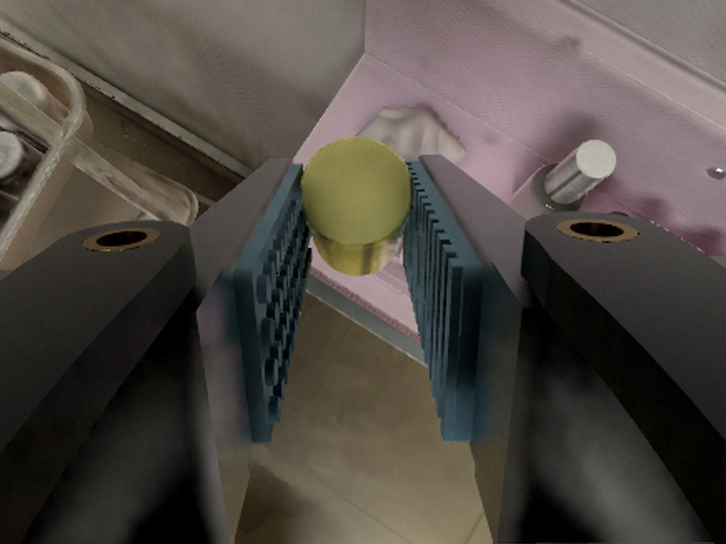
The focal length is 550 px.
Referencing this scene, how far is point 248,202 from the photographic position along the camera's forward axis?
0.077 meters

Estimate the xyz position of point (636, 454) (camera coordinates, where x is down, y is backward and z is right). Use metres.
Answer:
(0.015, -0.046, 0.023)

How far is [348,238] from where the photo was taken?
97mm

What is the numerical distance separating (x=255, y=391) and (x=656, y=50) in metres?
0.223

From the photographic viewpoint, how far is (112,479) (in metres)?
0.047

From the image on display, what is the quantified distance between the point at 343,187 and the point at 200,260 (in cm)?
4.7

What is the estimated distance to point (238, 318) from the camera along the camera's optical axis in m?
0.057

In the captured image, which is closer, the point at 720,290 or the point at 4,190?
the point at 720,290

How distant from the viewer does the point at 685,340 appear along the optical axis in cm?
2.8

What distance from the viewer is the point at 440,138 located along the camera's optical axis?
0.297 meters

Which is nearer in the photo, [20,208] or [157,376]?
[157,376]

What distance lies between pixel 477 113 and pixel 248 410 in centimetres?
27.2

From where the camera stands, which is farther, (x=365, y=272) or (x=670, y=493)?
(x=365, y=272)

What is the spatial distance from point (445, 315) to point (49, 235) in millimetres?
708

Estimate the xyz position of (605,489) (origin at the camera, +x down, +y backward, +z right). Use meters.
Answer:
(0.019, -0.048, 0.021)

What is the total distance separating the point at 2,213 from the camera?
34.8 centimetres

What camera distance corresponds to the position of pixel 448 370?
0.197ft

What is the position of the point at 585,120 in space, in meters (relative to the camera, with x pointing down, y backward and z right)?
(-0.069, -0.254, 0.101)

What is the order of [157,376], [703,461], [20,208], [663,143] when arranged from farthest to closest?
[20,208] → [663,143] → [157,376] → [703,461]

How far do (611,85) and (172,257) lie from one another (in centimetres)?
22.8

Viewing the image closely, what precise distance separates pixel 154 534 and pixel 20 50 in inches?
16.32

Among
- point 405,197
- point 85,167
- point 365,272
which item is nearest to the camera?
point 405,197

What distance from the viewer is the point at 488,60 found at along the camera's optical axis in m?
0.254
